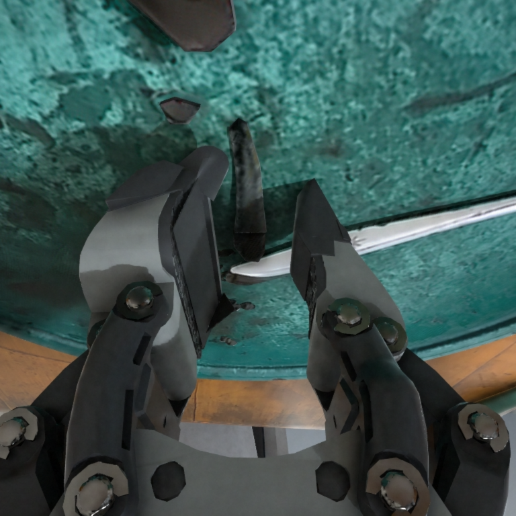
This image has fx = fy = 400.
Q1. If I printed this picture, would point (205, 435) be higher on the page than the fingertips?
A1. No.

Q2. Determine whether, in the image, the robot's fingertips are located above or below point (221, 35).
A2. The robot's fingertips appear below point (221, 35) in the image.

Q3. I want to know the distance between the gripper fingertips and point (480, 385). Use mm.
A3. Around 226 mm to point (480, 385).

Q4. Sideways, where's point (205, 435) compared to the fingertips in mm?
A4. Around 53 mm left.

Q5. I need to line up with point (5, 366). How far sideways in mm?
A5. 154 mm left, approximately.

